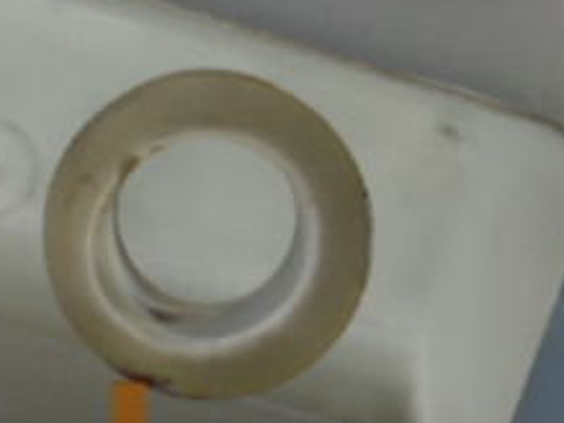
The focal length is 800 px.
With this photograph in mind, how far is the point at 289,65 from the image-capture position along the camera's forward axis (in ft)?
0.548

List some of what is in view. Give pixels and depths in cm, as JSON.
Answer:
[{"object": "clear tape roll", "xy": [148, 349], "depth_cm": 15.4}]

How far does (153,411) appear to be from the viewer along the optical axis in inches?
6.60

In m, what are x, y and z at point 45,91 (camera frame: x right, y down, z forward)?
(-0.050, -0.025, 0.163)

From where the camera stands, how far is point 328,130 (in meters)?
0.150

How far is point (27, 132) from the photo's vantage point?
165mm

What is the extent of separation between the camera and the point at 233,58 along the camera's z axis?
0.544 feet

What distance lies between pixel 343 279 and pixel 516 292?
3.0 cm

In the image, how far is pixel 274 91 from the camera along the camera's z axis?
0.483 feet

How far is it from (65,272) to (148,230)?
26mm

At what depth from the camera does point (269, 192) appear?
0.172 metres

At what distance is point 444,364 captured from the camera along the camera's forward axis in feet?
0.547

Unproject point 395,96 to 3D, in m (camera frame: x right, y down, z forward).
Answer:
(0.023, -0.024, 0.171)
